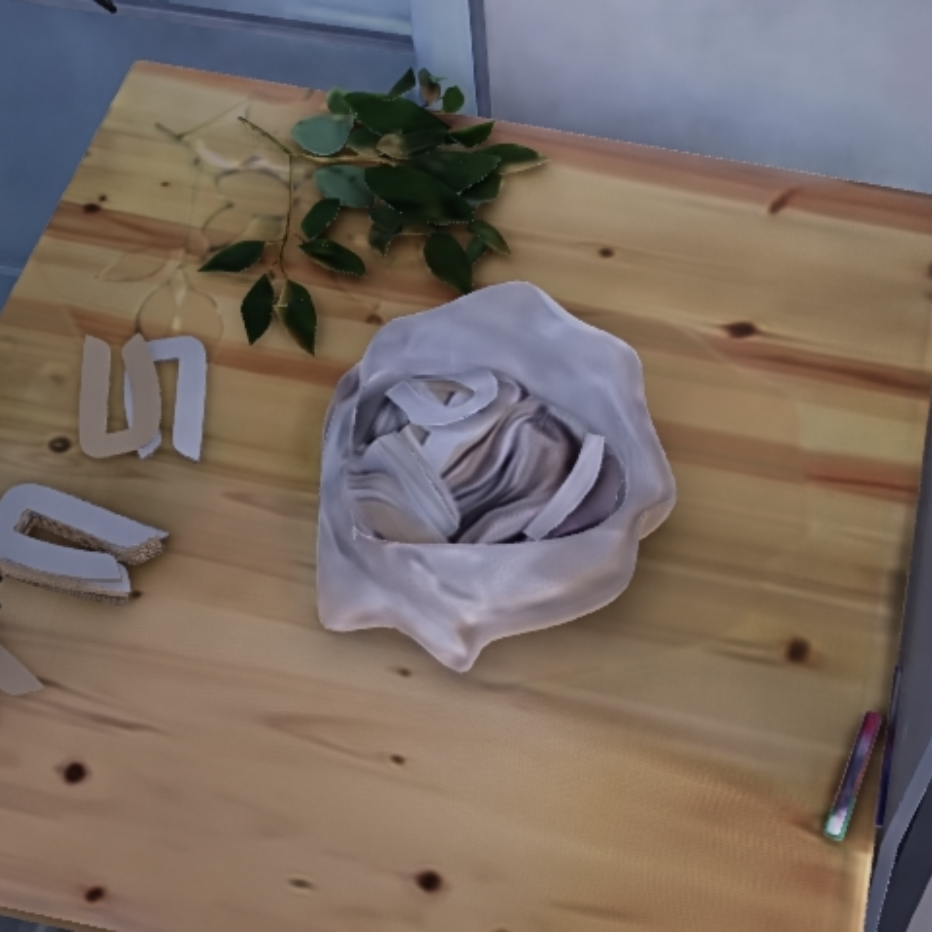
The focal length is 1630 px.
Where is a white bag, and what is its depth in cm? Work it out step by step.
Pixel: (573, 364)
Edges: (318, 524), (654, 428)
Size in pixels = √((654 - 318)² + (524 - 428)²) = 349 px
Actual size ≈ 26.0 cm
Depth = focal length × actual size / size in pixels = 1630 × 26.0 / 349 = 121.4 cm
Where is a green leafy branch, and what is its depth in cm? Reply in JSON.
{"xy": [416, 208], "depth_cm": 141.0}
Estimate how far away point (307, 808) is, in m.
1.14
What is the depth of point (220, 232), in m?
1.43
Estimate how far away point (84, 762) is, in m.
1.16
